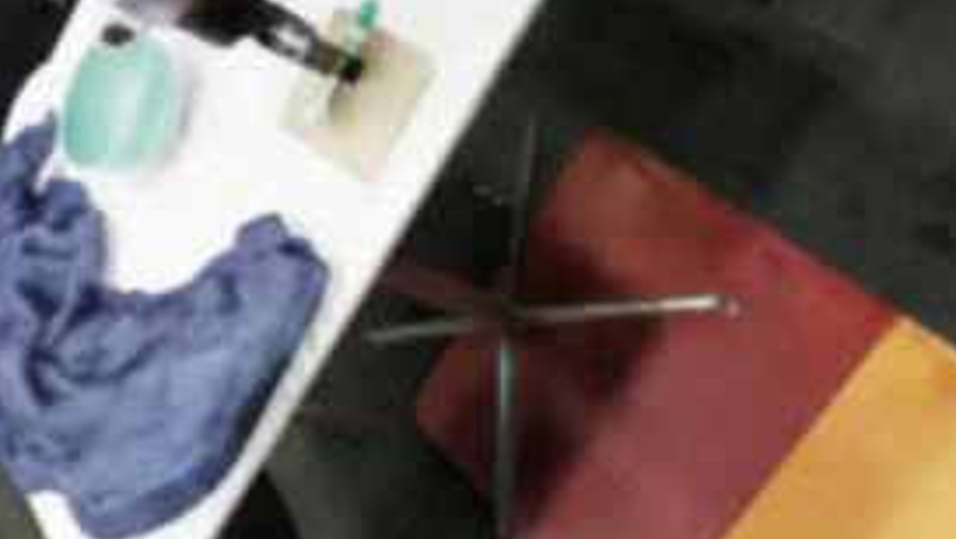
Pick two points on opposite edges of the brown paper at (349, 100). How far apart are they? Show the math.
Actual size ≈ 11.6 cm
Endpoints: (325, 145), (389, 31)
Size in the image = √((389 − 325)² + (145 − 31)²) = 131 px
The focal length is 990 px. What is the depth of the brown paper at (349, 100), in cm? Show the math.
Distance from the camera = focal length × actual size ÷ size in the image = 990 × 11.6 ÷ 131 = 87.7 cm
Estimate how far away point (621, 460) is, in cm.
147.8
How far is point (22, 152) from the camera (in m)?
1.225
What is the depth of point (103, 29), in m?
0.767
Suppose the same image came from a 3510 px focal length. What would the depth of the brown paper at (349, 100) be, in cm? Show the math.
Distance from the camera = focal length × actual size ÷ size in the image = 3510 × 11.6 ÷ 131 = 310.8 cm
